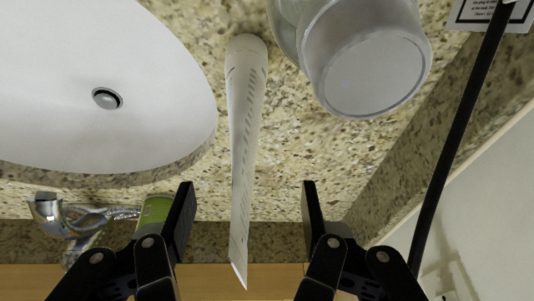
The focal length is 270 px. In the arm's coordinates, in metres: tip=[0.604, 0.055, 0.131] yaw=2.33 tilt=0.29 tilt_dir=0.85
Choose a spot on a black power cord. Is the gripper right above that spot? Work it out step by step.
Black power cord: at (431, 201)
Where the gripper would land: (250, 68)
Gap right in the image ≈ 0.118 m
Gap up in the image ≈ -0.021 m
Image right, in the arm's axes = (cos(yaw), sin(yaw)) = (cos(2.33), sin(2.33)) = (-0.688, 0.725)
Image up, in the arm's axes = (-sin(yaw), cos(yaw)) = (-0.725, -0.688)
Move = gap right × image right + gap up × image up = 0.118 × (-0.688, 0.725) + (-0.021) × (-0.725, -0.688) = (-0.066, 0.100) m
Target = tip + move = (0.604, 0.055) + (-0.066, 0.100) = (0.538, 0.155) m
Distance to move = √((-0.066)² + 0.100²) = 0.120 m
Lined up (within 0.02 m)? 0.120 ≥ 0.02, so no
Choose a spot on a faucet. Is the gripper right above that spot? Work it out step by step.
Faucet: at (92, 235)
Where the gripper would land: (250, 68)
Gap right in the image ≈ -0.260 m
Gap up in the image ≈ -0.276 m
Image right, in the arm's axes = (cos(yaw), sin(yaw)) = (cos(2.33), sin(2.33)) = (-0.688, 0.725)
Image up, in the arm's axes = (-sin(yaw), cos(yaw)) = (-0.725, -0.688)
Move = gap right × image right + gap up × image up = -0.260 × (-0.688, 0.725) + (-0.276) × (-0.725, -0.688) = (0.379, 0.001) m
Target = tip + move = (0.604, 0.055) + (0.379, 0.001) = (0.983, 0.056) m
Distance to move = √(0.379² + 0.001²) = 0.379 m
Lined up (within 0.02 m)? 0.379 ≥ 0.02, so no
